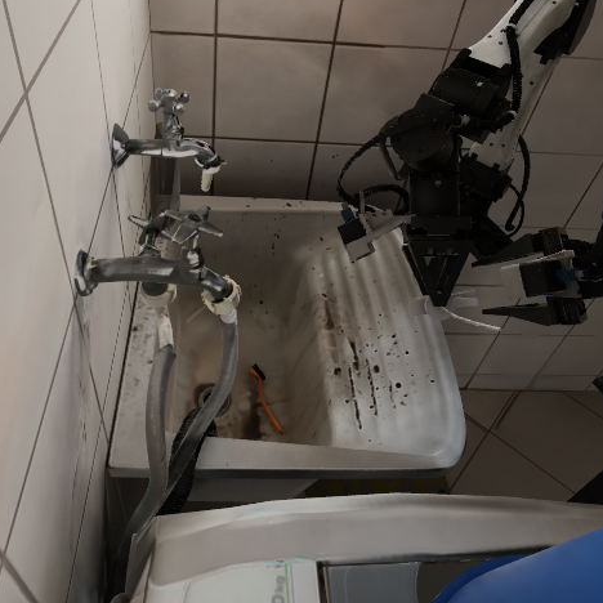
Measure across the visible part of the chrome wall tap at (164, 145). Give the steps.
Real size: about 13.7 cm
Edges: (112, 132), (226, 161)
Apparent size = sqrt((226 - 112)^2 + (161 - 132)^2) = 118 px
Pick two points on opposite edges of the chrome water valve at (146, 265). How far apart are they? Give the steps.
Real size: about 11.4 cm
Edges: (74, 264), (204, 266)
Apparent size = sqrt((204 - 74)^2 + (266 - 264)^2) = 130 px
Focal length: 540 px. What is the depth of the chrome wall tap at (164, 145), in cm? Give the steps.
Distance = focal length * real size / apparent size = 540 * 13.7 / 118 = 62.7 cm
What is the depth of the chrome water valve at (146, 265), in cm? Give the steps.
Distance = focal length * real size / apparent size = 540 * 11.4 / 130 = 47.4 cm
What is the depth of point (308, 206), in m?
1.057
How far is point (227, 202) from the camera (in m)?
1.039
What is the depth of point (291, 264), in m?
1.116
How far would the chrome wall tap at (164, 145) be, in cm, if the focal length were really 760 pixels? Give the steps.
Distance = focal length * real size / apparent size = 760 * 13.7 / 118 = 88.2 cm
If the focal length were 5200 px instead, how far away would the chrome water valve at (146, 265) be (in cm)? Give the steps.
Distance = focal length * real size / apparent size = 5200 * 11.4 / 130 = 456.0 cm
